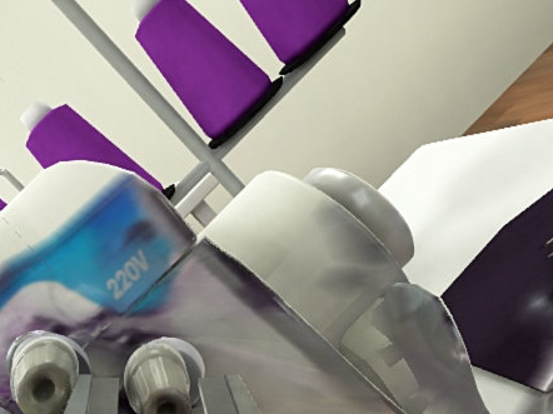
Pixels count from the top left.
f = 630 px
What's the 3D distance the spot at pixel x=167, y=30 to the purple thread cone near x=168, y=24? In cm, please. Tell me briefly. That's roughly 0.5 centimetres.
Work out how far the spot at pixel x=104, y=250 is from the spot at pixel x=334, y=387. In cm, please. Tell me briefly. Somewhere around 9.8 centimetres.
How distant is the spot at pixel x=18, y=314 from the spot at pixel x=426, y=392? In cm, please. Tell me briefly. ~16.9 centimetres
Say the depth of the purple thread cone near x=168, y=24. In cm, please. Tell me briefly. Its depth is about 51.8 centimetres.
closer one? the spot at pixel x=283, y=247 / the spot at pixel x=167, y=30
Tell me briefly. Closer: the spot at pixel x=283, y=247
Which is at a greater distance from the camera, the spot at pixel x=426, y=392 or the spot at pixel x=18, y=314? Tell me briefly. Probably the spot at pixel x=426, y=392.
Looking at this photo, is the spot at pixel x=334, y=387 or the spot at pixel x=377, y=196 farther from where the picture was taken? Tell me briefly. The spot at pixel x=377, y=196 is more distant.
